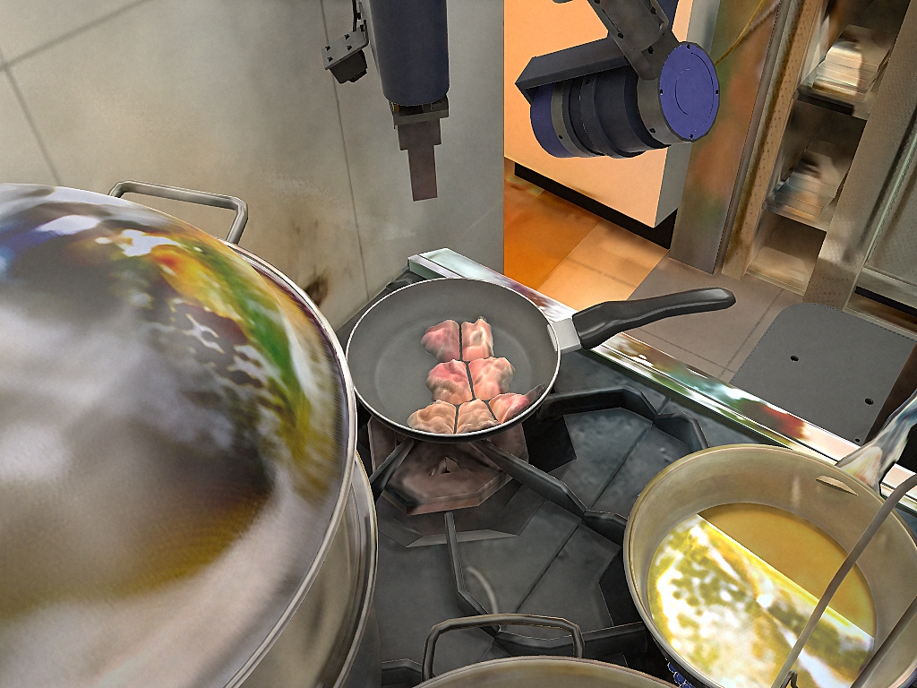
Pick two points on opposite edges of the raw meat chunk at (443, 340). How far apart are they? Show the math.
Actual size: about 3.5 cm
Edges: (421, 341), (459, 340)
Size in the image = sqrt((459 - 421)^2 + (341 - 340)^2) = 38 px
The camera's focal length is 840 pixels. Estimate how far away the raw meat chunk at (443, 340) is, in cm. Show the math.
Distance = focal length * actual size / size in the image = 840 * 3.5 / 38 = 77.4 cm
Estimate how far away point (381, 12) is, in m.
0.503
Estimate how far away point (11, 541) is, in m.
0.264
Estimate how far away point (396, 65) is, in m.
0.527
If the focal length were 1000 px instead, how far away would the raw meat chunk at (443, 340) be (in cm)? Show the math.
Distance = focal length * actual size / size in the image = 1000 * 3.5 / 38 = 92.1 cm
